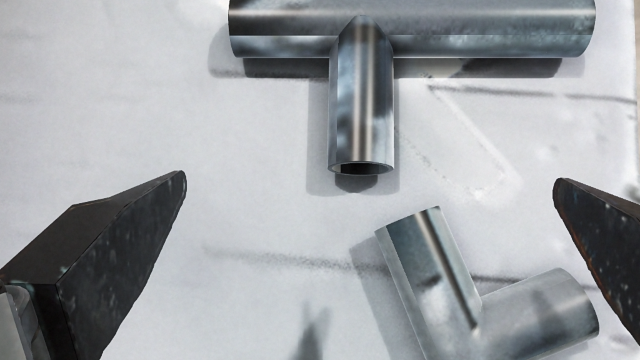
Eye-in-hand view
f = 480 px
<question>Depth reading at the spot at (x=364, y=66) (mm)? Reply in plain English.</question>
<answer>Measured from the camera, the spot at (x=364, y=66) is 222 mm away.</answer>
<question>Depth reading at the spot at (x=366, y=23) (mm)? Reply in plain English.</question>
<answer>Measured from the camera, the spot at (x=366, y=23) is 226 mm away.</answer>
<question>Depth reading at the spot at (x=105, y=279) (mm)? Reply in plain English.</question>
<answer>Measured from the camera, the spot at (x=105, y=279) is 88 mm away.</answer>
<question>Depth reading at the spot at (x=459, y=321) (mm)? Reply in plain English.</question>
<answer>Measured from the camera, the spot at (x=459, y=321) is 198 mm away.</answer>
